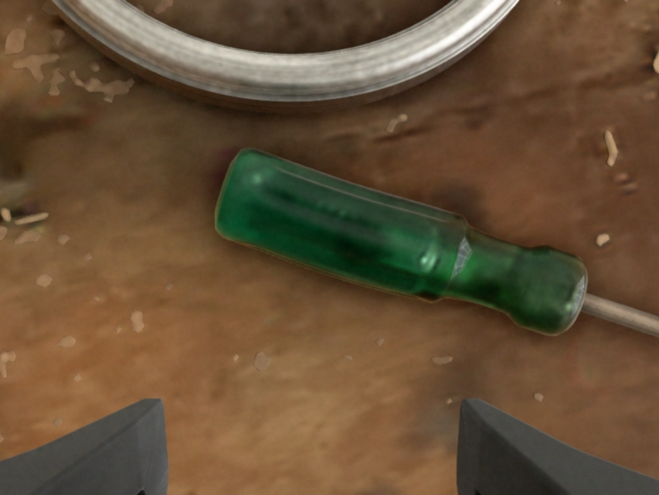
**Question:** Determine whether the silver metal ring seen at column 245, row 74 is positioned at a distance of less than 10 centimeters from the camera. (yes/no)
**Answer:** No

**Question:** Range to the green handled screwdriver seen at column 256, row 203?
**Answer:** 21 centimeters

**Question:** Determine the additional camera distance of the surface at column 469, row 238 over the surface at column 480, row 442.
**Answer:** 11 centimeters

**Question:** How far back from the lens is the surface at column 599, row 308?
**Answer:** 23 centimeters

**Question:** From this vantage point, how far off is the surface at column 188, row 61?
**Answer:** 22 centimeters

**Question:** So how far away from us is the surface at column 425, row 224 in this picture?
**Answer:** 22 centimeters

